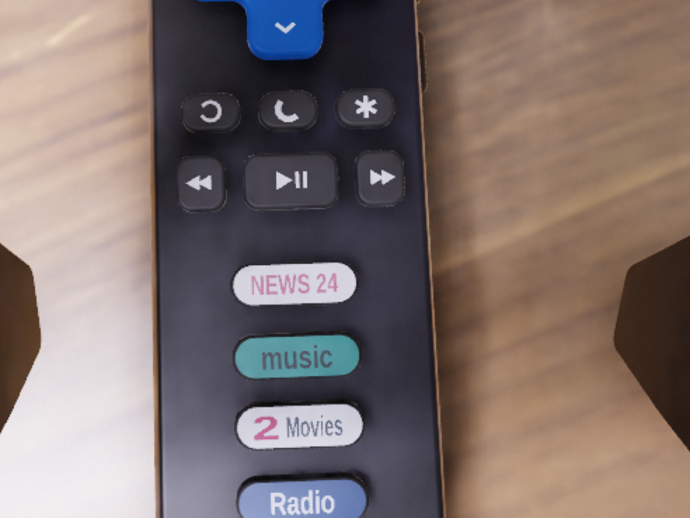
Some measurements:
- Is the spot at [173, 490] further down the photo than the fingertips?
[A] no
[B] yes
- B
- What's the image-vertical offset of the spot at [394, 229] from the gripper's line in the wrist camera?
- up: 0.3 centimeters
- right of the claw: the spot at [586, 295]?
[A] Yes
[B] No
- A
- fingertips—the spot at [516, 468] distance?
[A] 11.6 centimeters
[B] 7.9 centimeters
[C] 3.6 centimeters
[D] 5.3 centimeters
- D
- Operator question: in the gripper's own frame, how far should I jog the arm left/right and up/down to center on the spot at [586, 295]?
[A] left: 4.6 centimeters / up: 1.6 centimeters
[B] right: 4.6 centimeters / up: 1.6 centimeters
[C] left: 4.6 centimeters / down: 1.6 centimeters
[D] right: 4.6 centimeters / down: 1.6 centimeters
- D
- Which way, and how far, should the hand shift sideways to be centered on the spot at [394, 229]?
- right: 1.0 centimeters
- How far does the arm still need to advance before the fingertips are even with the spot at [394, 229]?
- 1.5 centimeters
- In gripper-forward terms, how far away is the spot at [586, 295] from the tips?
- 2.8 centimeters
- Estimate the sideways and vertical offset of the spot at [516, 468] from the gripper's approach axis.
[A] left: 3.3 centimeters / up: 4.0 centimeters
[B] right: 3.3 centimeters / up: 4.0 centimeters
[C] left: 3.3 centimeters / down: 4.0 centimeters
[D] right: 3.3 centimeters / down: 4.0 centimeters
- D
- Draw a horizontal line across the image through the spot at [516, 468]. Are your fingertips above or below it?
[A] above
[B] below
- A
